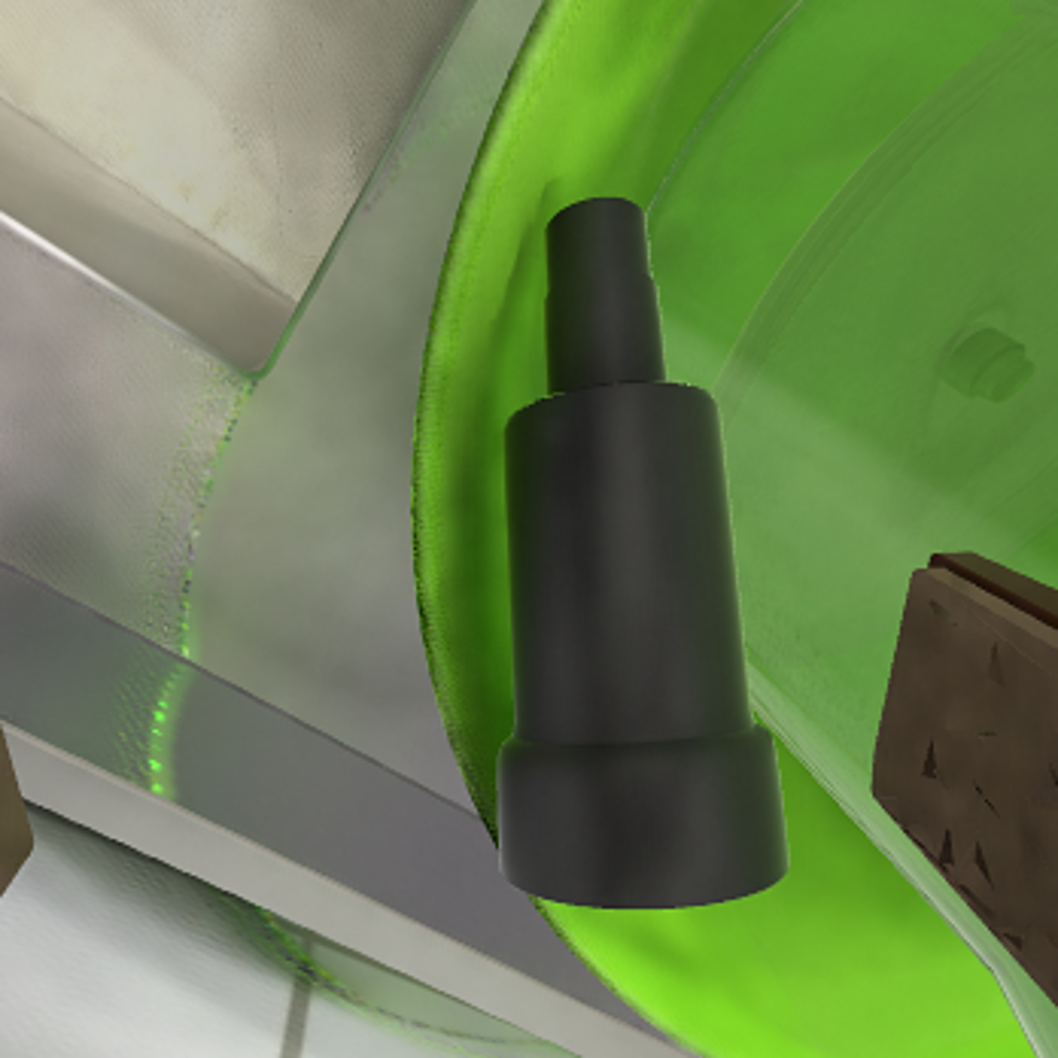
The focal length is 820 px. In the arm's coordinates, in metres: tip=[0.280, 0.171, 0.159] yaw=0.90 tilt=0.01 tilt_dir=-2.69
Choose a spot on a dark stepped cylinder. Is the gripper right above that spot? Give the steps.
Dark stepped cylinder: pixel (658, 664)
Going straight down, the gripper lands at: (441, 507)
Gap right in the picture ≈ 0.031 m
Gap up in the picture ≈ -0.020 m
Picture right, in the arm's axes = (cos(yaw), sin(yaw)) = (cos(0.90), sin(0.90)) = (0.622, 0.783)
Picture up, in the arm's axes = (-sin(yaw), cos(yaw)) = (-0.783, 0.622)
Move = gap right × picture right + gap up × picture up = 0.031 × (0.622, 0.783) + (-0.020) × (-0.783, 0.622) = (0.035, 0.012) m
Goal = tip + move = (0.280, 0.171) + (0.035, 0.012) = (0.315, 0.183) m
Length of the move = √(0.035² + 0.012²) = 0.037 m
Lined up (within 0.02 m)? 0.037 ≥ 0.02, so no
